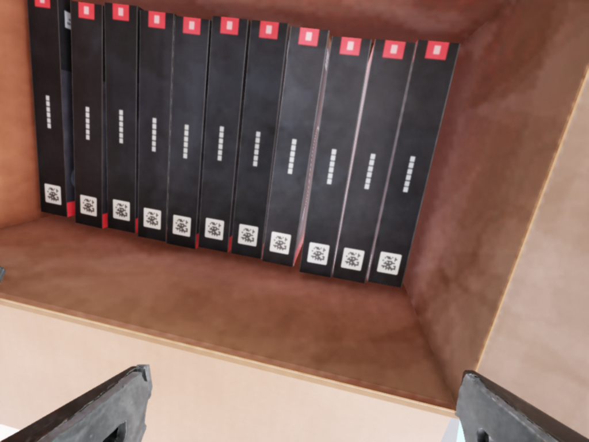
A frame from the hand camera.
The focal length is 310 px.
Horizontal alignment with the black box at <150, 149> requires moving which way, left or right?
Left for the black box at <150, 149>.

How far are the gripper fingertips from the surface at <256, 57>, in centimetres?
Roughly 21.8 centimetres.

The surface at <419, 38> left of the gripper? True or false?
False

To have my jaws aim straight at the black box at <150, 149>, which way in my camera view: up or down?
Up from the camera's view.

